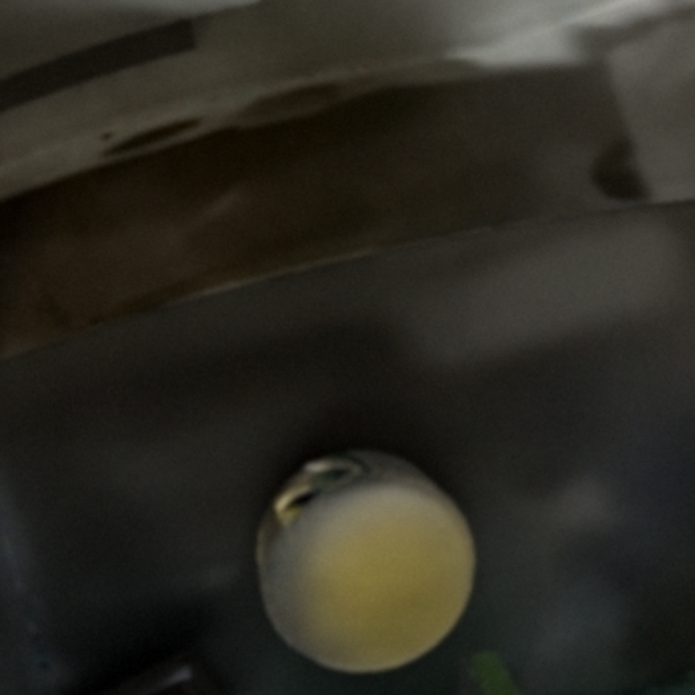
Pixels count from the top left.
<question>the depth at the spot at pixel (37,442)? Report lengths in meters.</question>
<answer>About 0.193 m</answer>
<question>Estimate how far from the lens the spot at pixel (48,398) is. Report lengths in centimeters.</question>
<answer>About 19.2 cm</answer>
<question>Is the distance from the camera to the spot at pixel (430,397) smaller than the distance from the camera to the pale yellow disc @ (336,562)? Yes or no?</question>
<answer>No</answer>
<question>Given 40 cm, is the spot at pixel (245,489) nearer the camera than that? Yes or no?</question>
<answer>Yes</answer>
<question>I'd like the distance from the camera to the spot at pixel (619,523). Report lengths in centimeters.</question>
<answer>About 22.9 cm</answer>
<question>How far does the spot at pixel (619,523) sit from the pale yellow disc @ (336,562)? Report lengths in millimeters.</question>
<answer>About 119 mm</answer>
